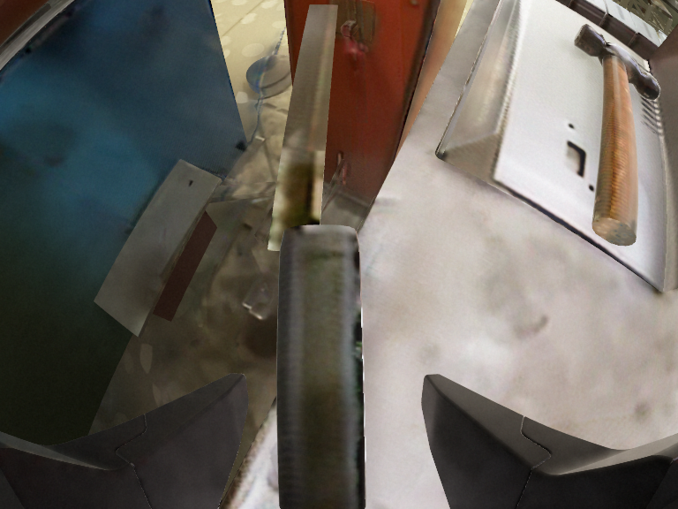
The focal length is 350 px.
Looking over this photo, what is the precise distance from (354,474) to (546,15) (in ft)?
1.145

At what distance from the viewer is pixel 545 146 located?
16.9 centimetres

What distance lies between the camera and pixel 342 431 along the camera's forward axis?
4.25 inches

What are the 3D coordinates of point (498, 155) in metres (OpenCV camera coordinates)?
(0.084, -0.052, 0.165)

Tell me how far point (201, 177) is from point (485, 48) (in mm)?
717

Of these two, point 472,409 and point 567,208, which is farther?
point 567,208

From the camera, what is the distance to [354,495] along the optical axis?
0.331ft

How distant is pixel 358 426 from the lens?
111mm

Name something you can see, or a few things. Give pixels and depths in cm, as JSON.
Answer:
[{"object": "hammer", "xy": [617, 148], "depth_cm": 14.9}, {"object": "grey rectangular slab", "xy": [141, 293], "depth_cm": 66.7}, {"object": "scraper", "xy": [325, 353], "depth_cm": 11.7}]

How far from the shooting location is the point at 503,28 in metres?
0.201

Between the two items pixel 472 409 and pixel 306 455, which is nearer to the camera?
pixel 472 409

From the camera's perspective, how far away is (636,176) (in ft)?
0.471

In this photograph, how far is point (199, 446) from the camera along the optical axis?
0.059m

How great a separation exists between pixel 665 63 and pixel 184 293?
110.0 cm

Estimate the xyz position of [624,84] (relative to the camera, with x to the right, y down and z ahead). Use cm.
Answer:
(20.0, -11.9, 16.6)

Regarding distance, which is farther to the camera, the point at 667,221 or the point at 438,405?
the point at 667,221

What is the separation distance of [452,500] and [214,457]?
54mm

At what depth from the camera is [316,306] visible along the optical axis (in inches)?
4.83
